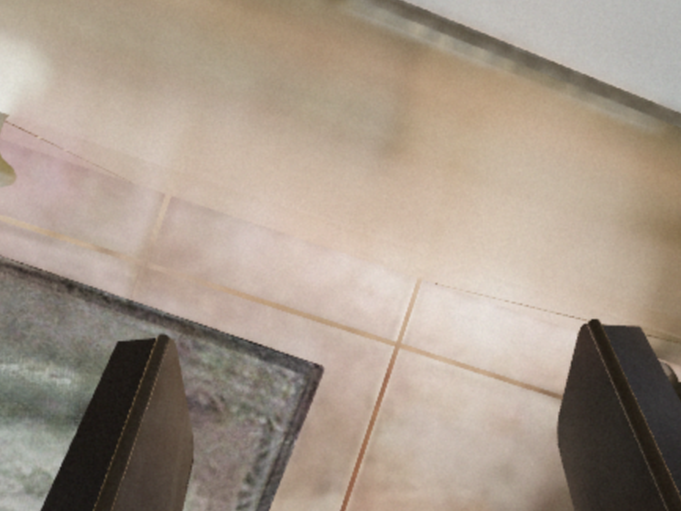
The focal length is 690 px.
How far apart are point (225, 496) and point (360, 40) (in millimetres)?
930

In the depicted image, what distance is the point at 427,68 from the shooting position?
5.2 cm

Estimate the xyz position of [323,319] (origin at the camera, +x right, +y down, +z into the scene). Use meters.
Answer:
(-0.023, 0.086, 0.924)

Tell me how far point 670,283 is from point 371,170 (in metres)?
0.06

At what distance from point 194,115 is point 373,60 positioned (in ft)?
0.20

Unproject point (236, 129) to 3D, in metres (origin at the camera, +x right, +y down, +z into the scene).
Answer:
(-0.017, -0.020, 0.111)

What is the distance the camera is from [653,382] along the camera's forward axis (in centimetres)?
7.2

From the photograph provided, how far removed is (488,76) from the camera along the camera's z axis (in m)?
0.05

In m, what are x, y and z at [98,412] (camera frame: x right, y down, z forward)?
(-0.025, 0.016, 0.072)

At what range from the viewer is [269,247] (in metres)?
0.91

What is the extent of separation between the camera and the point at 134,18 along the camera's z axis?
0.07m

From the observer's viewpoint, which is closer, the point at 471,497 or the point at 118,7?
the point at 118,7

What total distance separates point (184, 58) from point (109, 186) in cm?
85.6

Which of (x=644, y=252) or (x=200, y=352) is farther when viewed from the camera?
(x=200, y=352)

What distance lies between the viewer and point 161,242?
2.930 feet

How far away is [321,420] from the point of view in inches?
36.52

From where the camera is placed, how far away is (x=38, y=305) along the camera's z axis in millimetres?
869

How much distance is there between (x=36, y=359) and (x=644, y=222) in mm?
902

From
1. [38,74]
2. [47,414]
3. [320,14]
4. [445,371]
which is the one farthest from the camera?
[445,371]

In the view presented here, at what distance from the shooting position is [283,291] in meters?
0.92

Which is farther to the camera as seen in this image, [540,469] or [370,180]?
[540,469]

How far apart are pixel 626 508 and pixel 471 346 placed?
2.965ft

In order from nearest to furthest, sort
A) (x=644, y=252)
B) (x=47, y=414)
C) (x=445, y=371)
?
(x=644, y=252) → (x=47, y=414) → (x=445, y=371)
